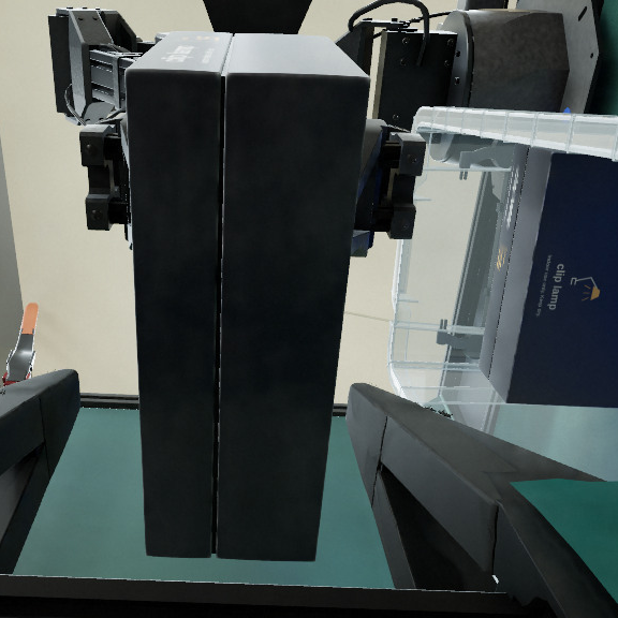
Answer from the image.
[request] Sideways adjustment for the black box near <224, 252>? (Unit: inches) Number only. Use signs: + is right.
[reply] +0.1
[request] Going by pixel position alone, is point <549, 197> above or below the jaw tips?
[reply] above
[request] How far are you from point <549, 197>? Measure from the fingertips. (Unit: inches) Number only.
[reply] 10.1
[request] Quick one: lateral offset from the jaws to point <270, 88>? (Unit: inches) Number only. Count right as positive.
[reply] +0.5
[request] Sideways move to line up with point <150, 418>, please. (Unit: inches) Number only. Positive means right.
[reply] -0.7
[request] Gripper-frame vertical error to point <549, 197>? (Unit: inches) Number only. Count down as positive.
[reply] +0.7
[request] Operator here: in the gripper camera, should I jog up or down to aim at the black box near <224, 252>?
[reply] up
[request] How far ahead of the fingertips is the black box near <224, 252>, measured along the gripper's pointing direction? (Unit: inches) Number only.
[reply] 0.4
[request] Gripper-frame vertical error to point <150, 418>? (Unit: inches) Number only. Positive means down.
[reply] +0.7
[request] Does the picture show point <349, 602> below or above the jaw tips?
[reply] below
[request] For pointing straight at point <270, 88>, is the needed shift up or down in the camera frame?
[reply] up
